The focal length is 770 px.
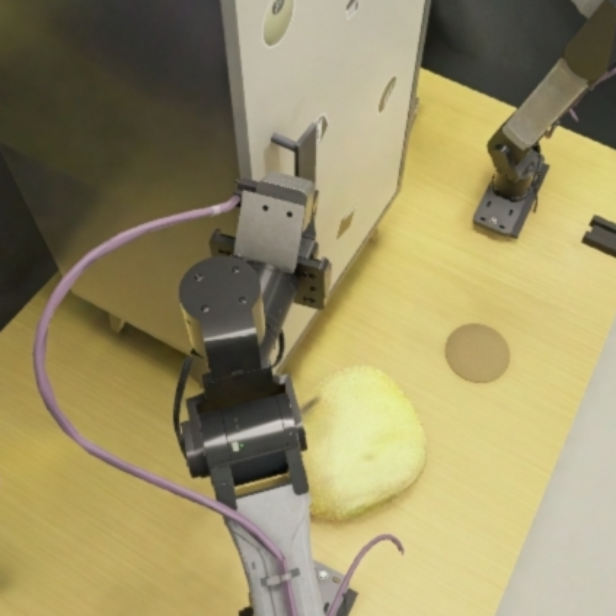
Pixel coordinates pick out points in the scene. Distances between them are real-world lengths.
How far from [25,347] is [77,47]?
2.245 feet

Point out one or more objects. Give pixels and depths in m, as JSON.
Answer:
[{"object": "brown round coaster", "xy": [468, 345], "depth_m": 1.195}, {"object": "pale yellow fluffy plush", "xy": [347, 436], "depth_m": 1.003}]

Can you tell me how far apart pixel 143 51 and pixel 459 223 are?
32.99 inches

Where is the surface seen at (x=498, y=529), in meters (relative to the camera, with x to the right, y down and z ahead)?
(0.262, 0.300, 1.061)

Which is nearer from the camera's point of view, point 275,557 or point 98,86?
point 275,557

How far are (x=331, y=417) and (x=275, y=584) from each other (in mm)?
470

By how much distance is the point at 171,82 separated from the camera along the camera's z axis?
58.6 cm

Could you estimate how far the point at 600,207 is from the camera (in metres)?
1.335

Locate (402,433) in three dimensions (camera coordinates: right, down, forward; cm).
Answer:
(12.4, 16.1, 101.1)

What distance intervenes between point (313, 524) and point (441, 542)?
0.570ft

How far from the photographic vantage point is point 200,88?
57.2 cm

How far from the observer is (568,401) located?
1152 millimetres

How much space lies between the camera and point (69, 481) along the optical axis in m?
1.101

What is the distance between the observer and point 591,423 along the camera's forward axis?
75.98 inches

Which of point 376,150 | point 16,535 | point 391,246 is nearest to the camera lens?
point 376,150

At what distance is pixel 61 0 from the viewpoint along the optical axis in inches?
22.77

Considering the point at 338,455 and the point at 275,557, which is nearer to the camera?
the point at 275,557

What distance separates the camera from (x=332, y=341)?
120.4 cm
